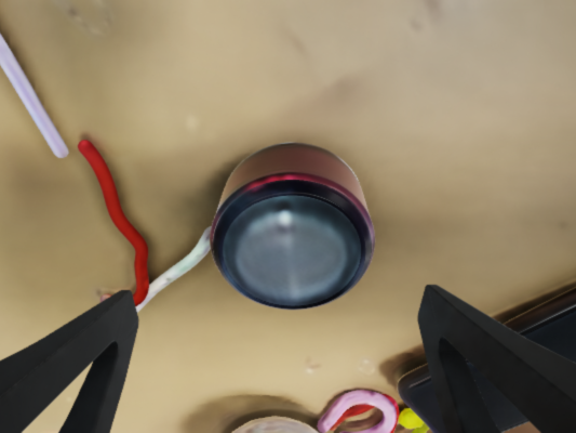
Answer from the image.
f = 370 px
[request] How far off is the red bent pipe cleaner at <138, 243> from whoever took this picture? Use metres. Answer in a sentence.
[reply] Measured from the camera, the red bent pipe cleaner at <138, 243> is 0.191m away.
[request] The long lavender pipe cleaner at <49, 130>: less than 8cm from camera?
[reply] no
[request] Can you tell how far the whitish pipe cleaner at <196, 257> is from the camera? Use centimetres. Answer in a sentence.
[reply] The range from the camera to the whitish pipe cleaner at <196, 257> is 18.9cm.
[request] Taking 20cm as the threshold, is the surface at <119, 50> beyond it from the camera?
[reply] no
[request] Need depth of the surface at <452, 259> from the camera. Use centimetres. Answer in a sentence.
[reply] From where the picture was taken, the surface at <452, 259> is about 20.3cm away.
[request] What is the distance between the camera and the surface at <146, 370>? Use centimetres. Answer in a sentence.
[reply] Looking through the camera, the surface at <146, 370> is about 25.3cm away.
